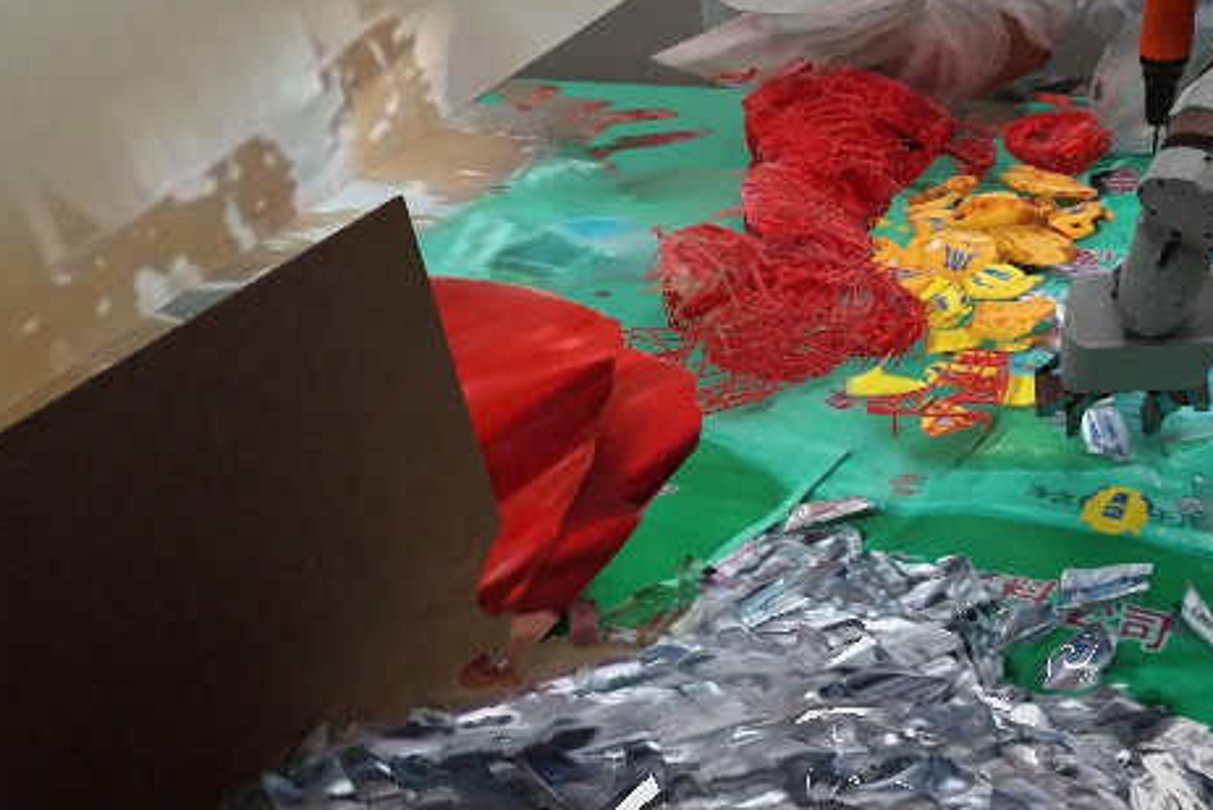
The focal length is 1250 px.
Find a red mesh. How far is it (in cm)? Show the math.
Location: (813, 305)
Edges: (694, 329), (835, 301)
Size in pixels = sqrt((835 - 694)^2 + (329 - 301)^2) = 144 px
Actual size ≈ 11.3 cm
Distance from the camera = focal length * actual size / size in pixels = 1250 * 11.3 / 144 = 98.1 cm
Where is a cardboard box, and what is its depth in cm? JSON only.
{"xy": [24, 648], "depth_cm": 49.6}
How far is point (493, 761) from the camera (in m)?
0.600
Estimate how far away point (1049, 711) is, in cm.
66.1
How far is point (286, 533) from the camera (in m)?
0.592
